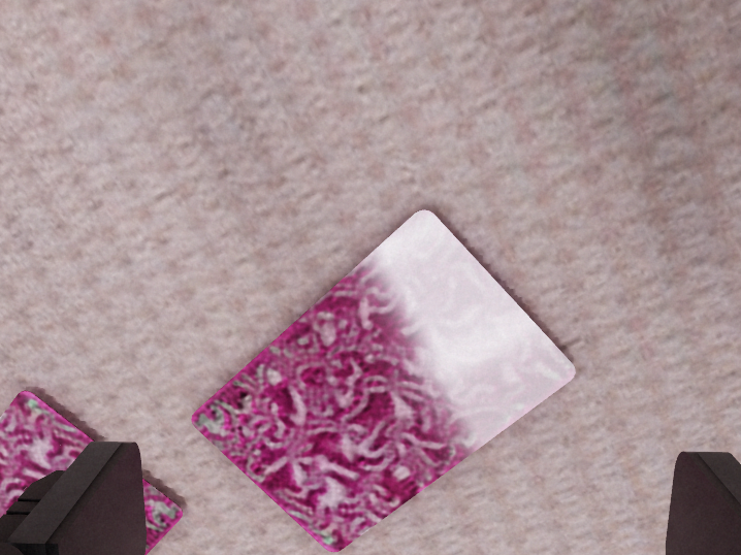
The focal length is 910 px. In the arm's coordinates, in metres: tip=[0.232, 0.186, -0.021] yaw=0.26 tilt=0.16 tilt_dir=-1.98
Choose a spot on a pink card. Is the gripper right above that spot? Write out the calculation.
Pink card: pixel (411, 307)
Where the gripper would land: (430, 320)
Gap right in the picture ~ -0.004 m
Gap up in the picture ~ 0.003 m
Picture right, in the arm's axes = (cos(yaw), sin(yaw)) = (cos(0.26), sin(0.26)) = (0.966, 0.257)
Picture up, in the arm's axes = (-sin(yaw), cos(yaw)) = (-0.257, 0.966)
Move = gap right * picture right + gap up * picture up = -0.004 * (0.966, 0.257) + 0.003 * (-0.257, 0.966) = (-0.005, 0.002) m
Goal = tip + move = (0.232, 0.186) + (-0.005, 0.002) = (0.227, 0.188) m
Distance to move = sqrt((-0.005)**2 + 0.002**2) = 0.005 m
Lined up (within 0.02 m)? 0.005 < 0.02, so yes
